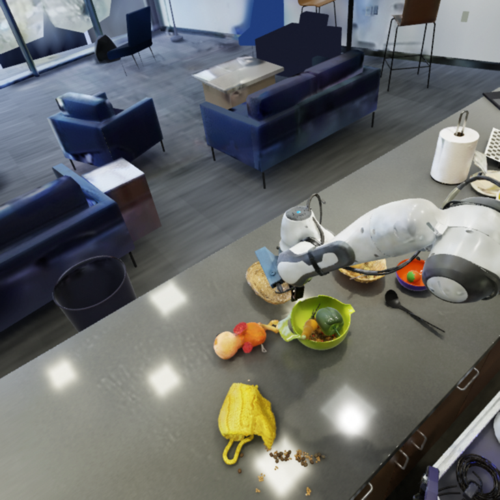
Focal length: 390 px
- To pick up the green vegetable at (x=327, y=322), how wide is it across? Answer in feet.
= 0.3
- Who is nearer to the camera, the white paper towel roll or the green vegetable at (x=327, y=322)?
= green vegetable
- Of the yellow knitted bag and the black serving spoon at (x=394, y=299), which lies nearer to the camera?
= yellow knitted bag
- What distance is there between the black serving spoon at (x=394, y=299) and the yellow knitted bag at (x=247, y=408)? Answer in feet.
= 2.1
